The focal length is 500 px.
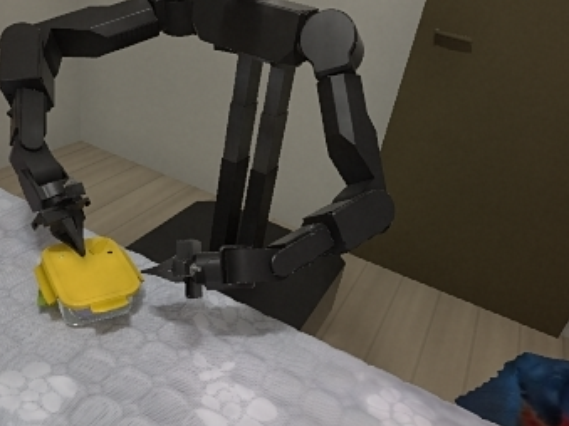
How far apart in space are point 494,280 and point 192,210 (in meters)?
1.204

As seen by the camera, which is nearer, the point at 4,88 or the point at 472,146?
the point at 4,88

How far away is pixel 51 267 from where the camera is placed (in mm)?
914

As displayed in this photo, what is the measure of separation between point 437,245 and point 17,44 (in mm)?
1624

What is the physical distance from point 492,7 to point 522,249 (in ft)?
2.847

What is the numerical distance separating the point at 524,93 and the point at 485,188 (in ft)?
1.183

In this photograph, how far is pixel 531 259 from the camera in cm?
191.2

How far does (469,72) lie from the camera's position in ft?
5.749

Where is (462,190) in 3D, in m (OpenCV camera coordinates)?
(0.666, -0.087, 1.918)

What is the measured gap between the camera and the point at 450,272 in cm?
206.8

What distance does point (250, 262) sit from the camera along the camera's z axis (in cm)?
85.7

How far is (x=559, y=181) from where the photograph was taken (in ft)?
5.803

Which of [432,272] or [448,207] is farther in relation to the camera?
[432,272]

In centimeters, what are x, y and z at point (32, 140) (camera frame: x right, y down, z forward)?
(-48.5, -14.1, 94.8)

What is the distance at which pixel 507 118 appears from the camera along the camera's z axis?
175.8cm

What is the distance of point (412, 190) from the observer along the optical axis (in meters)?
2.000
